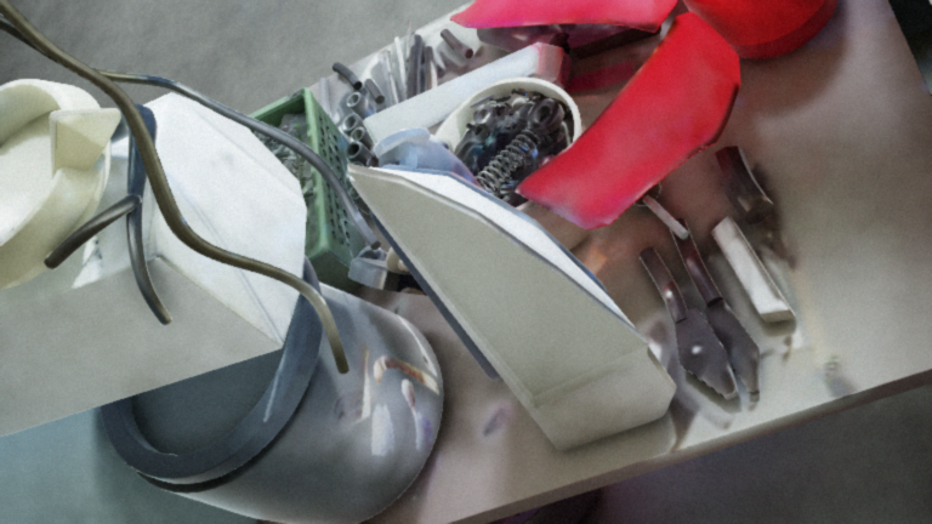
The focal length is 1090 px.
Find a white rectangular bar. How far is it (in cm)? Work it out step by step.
Position in the image: (774, 305)
Endpoints: (719, 224), (780, 319)
Apparent size = √((780 - 719)² + (319 - 224)²) = 113 px
Actual size ≈ 7.4 cm
Distance from the camera = focal length × actual size / apparent size = 1090 × 7.4 / 113 = 71.4 cm
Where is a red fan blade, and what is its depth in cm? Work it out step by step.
Position in the image: (663, 120)
Endpoints: (643, 65), (720, 136)
Apparent size = √((720 - 643)² + (136 - 65)²) = 105 px
Actual size ≈ 6.6 cm
Distance from the camera = focal length × actual size / apparent size = 1090 × 6.6 / 105 = 68.5 cm
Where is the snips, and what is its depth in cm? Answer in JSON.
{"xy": [702, 352], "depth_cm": 66.5}
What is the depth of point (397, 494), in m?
0.735
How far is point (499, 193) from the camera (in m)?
0.721
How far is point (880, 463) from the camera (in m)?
1.113
